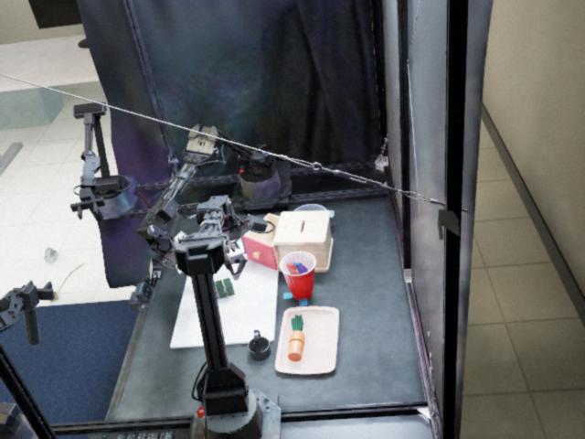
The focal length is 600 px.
Tell me the distance between the camera and the point at (286, 232). Use feet. Reply in plain English.
Answer: The point at (286, 232) has a depth from the camera of 5.7 ft.
Which one is closer up, the dark metal container near (252, 344) or the point at (430, 422)? Reply in plain English.
Answer: Between the dark metal container near (252, 344) and the point at (430, 422), the lens is nearest to the point at (430, 422).
What's the z-distance of the point at (415, 412) from the camera, in feet? Reply in plain English.
Answer: From where the picture was taken, the point at (415, 412) is about 4.4 ft away.
Estimate how far from the lens the point at (191, 400) is. Use feet. Reply in plain English.
Answer: From the lens, the point at (191, 400) is about 4.7 ft away.
